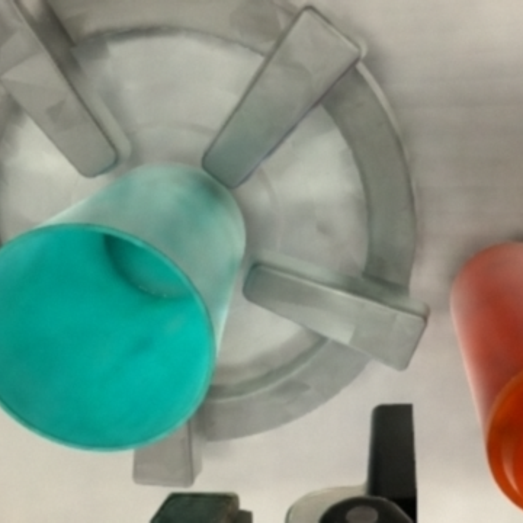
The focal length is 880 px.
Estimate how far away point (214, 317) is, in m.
0.170
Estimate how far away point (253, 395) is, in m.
0.250
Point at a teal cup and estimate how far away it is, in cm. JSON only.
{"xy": [125, 324], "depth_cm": 21.8}
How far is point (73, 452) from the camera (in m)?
0.271
